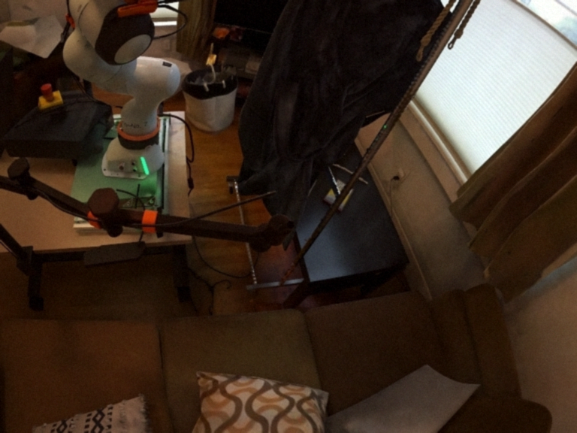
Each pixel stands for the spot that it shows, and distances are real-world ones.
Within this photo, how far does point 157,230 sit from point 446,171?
5.283 feet

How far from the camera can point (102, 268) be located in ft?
4.541

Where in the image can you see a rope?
(444, 13)

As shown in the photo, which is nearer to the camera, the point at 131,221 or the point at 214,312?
the point at 131,221

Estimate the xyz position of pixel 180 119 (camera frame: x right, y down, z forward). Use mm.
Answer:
(-429, -384, 1085)

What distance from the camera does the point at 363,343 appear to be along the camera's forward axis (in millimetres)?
1090

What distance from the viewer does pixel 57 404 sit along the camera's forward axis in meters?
0.649

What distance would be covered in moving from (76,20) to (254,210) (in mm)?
1573

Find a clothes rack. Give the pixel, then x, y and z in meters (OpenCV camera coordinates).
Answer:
(385,131), at (0.233, -0.204, 0.671)

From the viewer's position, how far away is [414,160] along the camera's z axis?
5.894 ft

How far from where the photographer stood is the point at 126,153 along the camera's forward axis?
0.808 meters

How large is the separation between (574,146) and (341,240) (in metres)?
1.072

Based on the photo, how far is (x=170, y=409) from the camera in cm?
79.6

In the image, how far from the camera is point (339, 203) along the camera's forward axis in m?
0.914

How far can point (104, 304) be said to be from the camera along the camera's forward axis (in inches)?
50.71

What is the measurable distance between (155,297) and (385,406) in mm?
1194

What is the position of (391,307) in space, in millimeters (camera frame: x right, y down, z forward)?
(455, 405, 1220)

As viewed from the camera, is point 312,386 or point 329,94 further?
point 312,386

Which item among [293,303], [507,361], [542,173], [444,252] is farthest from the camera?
[444,252]
